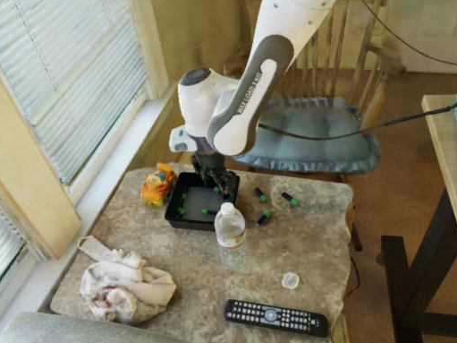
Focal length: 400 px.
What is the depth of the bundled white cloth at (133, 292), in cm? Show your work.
True size ≈ 20.3 cm
Endpoints: (84, 273), (167, 305)
Apparent size = √((167 − 84)² + (305 − 273)²) = 89 px
Distance from the camera = focal length × true size ÷ apparent size = 400 × 20.3 ÷ 89 = 91.2 cm
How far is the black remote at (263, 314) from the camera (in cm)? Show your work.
True size ≈ 21.1 cm
Endpoints: (224, 308), (328, 326)
Apparent size = √((328 − 224)² + (326 − 308)²) = 106 px
Distance from the camera = focal length × true size ÷ apparent size = 400 × 21.1 ÷ 106 = 79.6 cm
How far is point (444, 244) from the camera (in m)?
0.91
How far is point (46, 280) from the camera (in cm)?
104.4
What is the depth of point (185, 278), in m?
0.93
